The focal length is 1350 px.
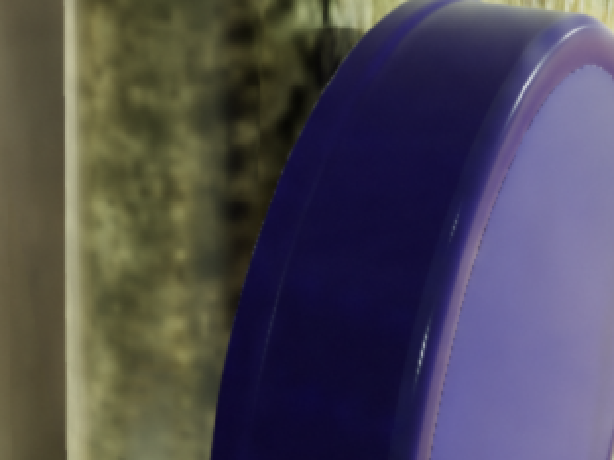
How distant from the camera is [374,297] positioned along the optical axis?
14.5 centimetres

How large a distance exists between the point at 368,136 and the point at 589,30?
4.2 centimetres

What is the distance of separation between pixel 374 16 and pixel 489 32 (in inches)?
1.30

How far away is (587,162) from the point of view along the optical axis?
0.190 m

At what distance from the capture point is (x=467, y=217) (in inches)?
5.77

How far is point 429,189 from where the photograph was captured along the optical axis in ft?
0.488

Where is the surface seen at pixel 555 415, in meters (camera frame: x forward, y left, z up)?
(0.196, -0.036, -0.027)

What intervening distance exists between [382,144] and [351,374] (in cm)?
2.7

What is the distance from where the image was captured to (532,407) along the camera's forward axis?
0.601ft

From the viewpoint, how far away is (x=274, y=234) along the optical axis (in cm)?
15.1

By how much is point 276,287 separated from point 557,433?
69 mm

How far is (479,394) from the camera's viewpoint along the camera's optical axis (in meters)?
0.160

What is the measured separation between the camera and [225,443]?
149 millimetres

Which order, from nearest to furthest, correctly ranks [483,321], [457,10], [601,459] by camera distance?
[483,321]
[457,10]
[601,459]

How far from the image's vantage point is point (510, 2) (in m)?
0.268

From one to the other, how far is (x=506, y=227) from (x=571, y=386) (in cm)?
5.2

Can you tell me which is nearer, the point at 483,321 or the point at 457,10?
the point at 483,321

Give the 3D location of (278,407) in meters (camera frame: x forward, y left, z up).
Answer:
(0.147, 0.003, -0.019)

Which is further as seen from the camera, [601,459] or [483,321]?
[601,459]

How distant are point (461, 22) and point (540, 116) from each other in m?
0.017

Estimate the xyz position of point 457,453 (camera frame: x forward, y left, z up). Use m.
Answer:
(0.155, -0.017, -0.026)

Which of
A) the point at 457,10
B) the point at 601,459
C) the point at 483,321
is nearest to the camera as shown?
the point at 483,321
